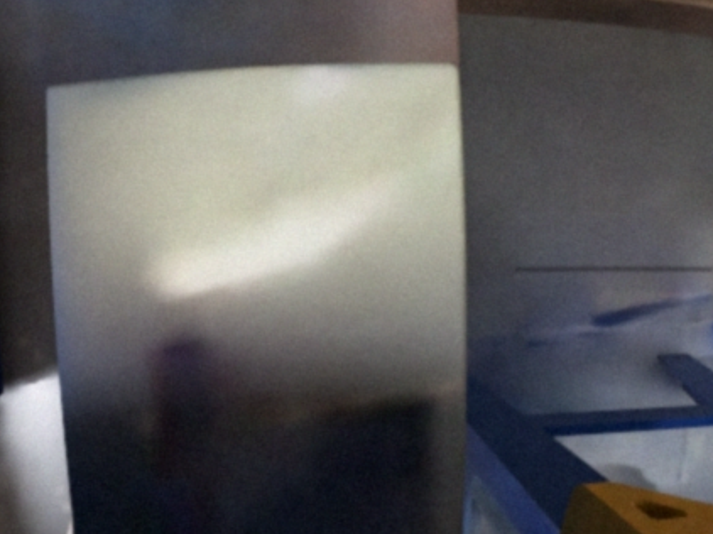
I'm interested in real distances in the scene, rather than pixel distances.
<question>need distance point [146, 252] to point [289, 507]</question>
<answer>~1.3 inches</answer>
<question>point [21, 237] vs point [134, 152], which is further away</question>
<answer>I'd go with point [21, 237].</answer>
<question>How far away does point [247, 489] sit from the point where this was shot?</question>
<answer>The depth is 3.4 inches.</answer>
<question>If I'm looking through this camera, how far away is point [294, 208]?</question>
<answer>It's 3.3 inches away.</answer>
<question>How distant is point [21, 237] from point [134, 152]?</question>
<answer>Looks like 6.4 inches.</answer>
